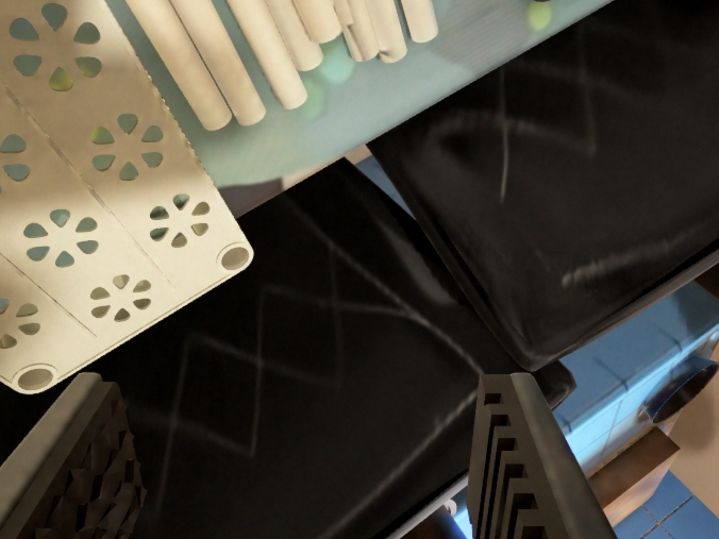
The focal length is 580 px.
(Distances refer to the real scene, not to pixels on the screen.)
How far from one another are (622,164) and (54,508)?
15.33 inches

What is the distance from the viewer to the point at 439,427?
376mm

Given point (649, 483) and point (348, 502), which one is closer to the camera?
point (348, 502)

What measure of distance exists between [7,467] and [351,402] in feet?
1.114

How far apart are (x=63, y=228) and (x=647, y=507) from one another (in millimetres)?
1470

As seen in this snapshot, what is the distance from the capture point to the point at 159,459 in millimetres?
395

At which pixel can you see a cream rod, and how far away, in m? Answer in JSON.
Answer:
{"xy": [262, 21], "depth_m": 0.260}

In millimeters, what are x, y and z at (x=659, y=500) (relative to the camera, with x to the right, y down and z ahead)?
(704, 541, 1334)

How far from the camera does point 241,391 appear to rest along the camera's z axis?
1.344ft

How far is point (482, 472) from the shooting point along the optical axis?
0.245ft

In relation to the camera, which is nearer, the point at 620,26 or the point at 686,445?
the point at 620,26

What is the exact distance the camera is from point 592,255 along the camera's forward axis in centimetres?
34.6

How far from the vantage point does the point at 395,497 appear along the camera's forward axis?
1.197ft

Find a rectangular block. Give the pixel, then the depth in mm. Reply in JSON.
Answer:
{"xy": [616, 486], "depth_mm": 1070}

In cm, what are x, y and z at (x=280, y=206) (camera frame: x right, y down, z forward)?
(-6.2, -4.9, 44.9)

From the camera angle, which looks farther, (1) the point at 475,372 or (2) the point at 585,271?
(1) the point at 475,372

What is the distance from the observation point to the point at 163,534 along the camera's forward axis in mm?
376

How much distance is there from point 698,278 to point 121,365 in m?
1.516

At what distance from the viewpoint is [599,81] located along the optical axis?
1.353 ft
